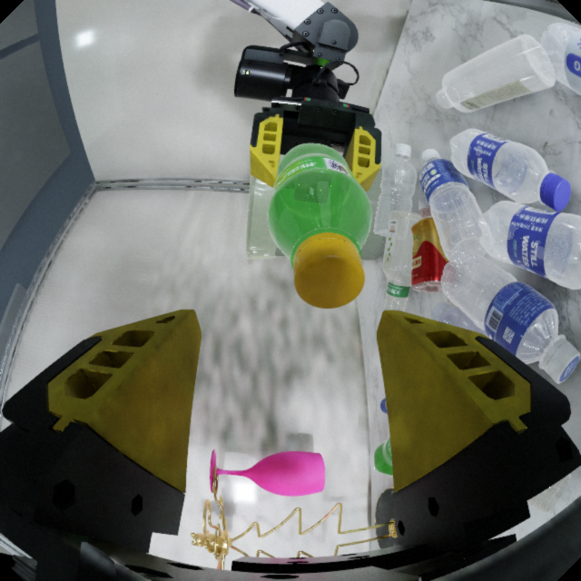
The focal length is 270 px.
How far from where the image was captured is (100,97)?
0.54m

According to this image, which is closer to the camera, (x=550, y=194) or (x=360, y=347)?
(x=550, y=194)

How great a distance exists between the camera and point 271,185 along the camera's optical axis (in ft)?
0.70

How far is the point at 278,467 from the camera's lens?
0.34m

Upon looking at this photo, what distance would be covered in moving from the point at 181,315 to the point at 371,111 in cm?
82.4

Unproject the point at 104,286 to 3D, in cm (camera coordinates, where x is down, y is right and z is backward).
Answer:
(-1.1, -50.4, -61.9)

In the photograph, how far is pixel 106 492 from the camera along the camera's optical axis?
3.3cm

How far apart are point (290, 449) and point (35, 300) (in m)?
0.80

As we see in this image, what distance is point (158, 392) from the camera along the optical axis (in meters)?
0.06

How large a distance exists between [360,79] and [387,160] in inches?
11.21

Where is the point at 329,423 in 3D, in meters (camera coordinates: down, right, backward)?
(0.286, 0.083, -0.532)

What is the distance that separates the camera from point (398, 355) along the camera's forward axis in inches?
3.09

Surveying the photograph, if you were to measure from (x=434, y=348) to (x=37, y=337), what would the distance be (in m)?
0.85

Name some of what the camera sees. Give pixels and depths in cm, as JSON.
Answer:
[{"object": "gold cup rack", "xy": [390, 540], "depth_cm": 29.2}, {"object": "clear plastic bottle", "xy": [393, 194], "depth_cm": 41.4}, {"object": "green plastic bottle", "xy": [302, 196], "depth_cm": 12.8}, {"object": "translucent plastic bottle", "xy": [497, 69], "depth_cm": 14.5}]

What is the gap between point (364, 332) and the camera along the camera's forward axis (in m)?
0.62

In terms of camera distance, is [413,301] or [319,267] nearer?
[319,267]

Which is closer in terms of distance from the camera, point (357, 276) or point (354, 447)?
point (357, 276)

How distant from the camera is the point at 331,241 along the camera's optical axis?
107 mm
